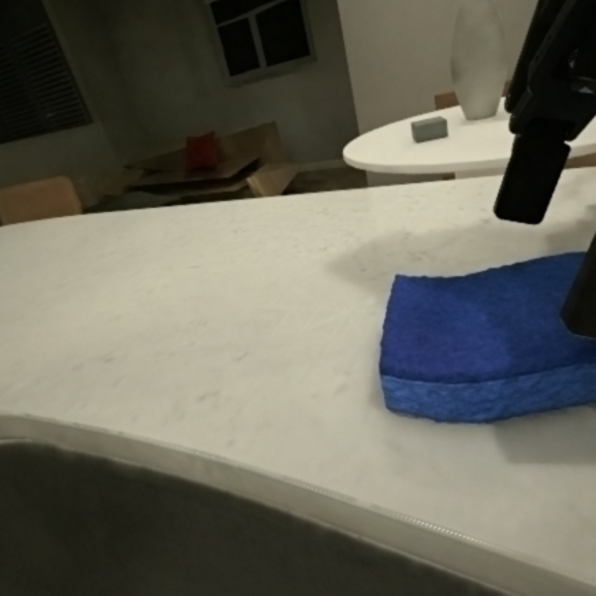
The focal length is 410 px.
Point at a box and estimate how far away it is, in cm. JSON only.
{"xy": [431, 125], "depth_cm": 140.5}
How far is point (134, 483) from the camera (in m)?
0.192
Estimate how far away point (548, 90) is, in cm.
15.6
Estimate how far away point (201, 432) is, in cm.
16.9
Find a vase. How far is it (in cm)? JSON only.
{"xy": [480, 8], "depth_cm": 141.4}
